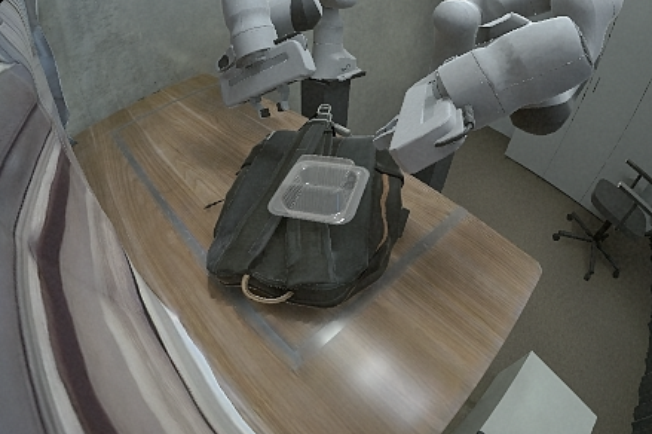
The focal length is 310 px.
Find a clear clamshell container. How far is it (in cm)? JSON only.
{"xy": [317, 190], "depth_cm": 43.0}
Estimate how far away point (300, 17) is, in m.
0.459
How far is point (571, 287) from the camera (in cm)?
165.3
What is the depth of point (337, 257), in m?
0.444
